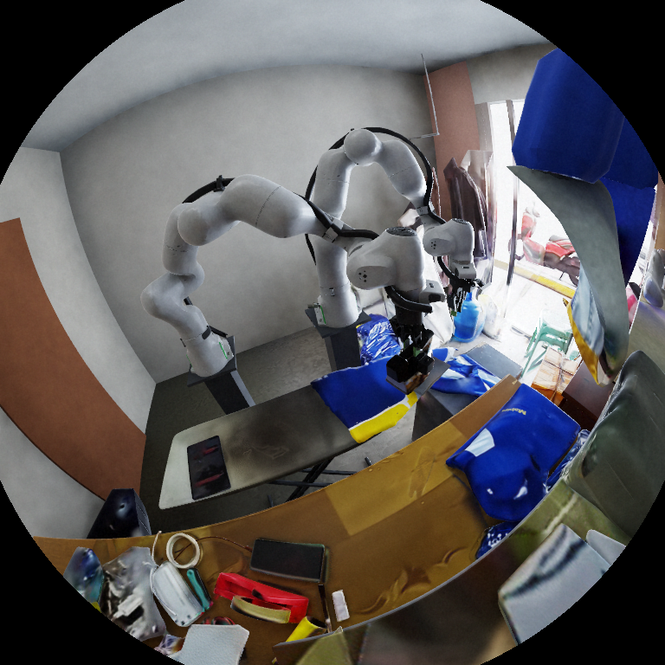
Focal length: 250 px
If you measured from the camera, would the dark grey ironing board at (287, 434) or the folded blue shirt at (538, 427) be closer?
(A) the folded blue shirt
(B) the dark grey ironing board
A
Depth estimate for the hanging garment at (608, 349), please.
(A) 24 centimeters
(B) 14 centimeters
A
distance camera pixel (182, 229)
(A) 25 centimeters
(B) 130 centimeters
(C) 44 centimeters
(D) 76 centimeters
C
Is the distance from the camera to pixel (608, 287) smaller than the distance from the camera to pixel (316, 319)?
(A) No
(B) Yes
B
